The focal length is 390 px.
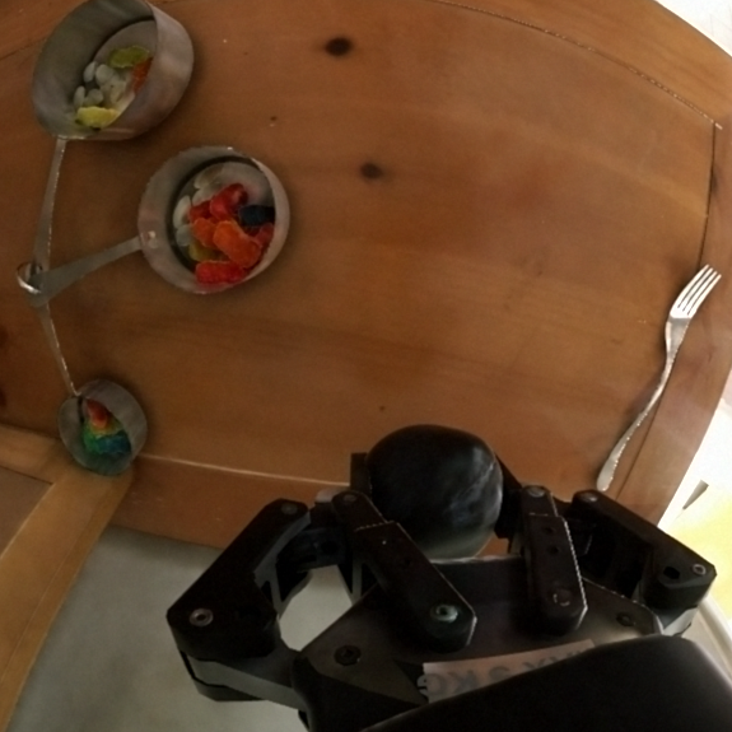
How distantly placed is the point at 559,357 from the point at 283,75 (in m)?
0.226

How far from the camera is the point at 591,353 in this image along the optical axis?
0.725ft

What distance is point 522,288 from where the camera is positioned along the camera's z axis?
0.208 metres

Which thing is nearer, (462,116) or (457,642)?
(457,642)

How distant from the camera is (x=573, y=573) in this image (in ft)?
0.228

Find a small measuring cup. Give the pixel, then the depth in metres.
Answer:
(102, 394), 0.202 metres

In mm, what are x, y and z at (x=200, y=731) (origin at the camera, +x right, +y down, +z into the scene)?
(-106, 231, 154)

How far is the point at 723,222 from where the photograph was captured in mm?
186

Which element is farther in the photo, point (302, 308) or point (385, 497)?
point (302, 308)

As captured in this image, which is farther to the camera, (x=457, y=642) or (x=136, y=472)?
(x=136, y=472)

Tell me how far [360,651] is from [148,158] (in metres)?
0.242

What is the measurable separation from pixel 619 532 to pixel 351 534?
81 millimetres

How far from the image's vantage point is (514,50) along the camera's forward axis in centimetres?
15.9

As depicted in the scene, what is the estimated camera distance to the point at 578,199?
18.9 cm

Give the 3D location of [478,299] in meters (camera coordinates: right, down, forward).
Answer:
(0.062, -0.037, 0.210)

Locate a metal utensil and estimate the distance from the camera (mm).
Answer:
[677, 322], 211 mm

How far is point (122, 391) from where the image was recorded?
0.711 feet

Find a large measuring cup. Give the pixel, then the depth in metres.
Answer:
(176,59), 0.136 metres

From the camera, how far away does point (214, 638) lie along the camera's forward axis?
0.058 meters

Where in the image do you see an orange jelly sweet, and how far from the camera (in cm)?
(228, 234), 17.4 cm

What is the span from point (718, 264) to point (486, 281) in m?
0.193
